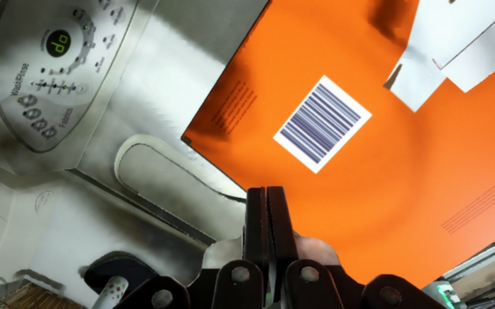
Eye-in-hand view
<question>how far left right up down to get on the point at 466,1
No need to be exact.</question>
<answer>Just 8 cm to the right and 7 cm up.</answer>
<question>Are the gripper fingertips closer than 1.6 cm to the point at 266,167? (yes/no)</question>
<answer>no</answer>
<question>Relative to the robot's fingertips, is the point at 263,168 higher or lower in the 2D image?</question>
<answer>The point at 263,168 is higher in the 2D image.</answer>
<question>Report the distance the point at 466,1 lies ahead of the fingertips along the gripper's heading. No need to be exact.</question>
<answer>About 4 cm.</answer>
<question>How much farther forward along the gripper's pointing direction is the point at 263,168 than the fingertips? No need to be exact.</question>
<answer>The point at 263,168 is 4 cm ahead.</answer>
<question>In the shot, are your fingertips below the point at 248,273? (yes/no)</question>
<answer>No.</answer>
